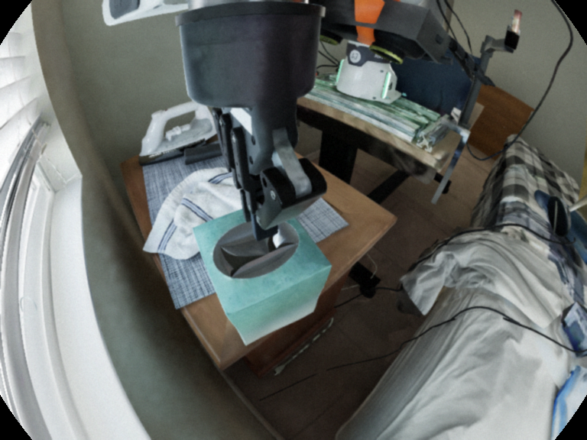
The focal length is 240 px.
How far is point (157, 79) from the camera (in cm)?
69.5
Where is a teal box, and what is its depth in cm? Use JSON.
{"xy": [255, 284], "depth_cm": 20.5}
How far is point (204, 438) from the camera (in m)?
0.192
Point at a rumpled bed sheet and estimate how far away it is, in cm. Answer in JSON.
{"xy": [528, 276], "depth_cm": 30.7}
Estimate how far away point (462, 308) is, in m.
0.362
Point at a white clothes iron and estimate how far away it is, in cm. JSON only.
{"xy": [162, 147], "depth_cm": 54.2}
